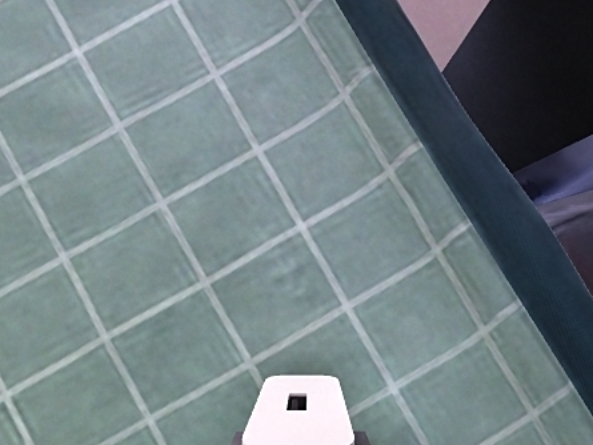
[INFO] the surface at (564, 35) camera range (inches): 10
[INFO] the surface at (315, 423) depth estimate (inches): 3
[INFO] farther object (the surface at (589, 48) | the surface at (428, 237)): surface at (589, 48)
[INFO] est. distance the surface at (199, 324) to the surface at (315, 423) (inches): 3
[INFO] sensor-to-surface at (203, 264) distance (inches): 6
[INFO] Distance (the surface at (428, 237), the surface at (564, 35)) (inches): 9
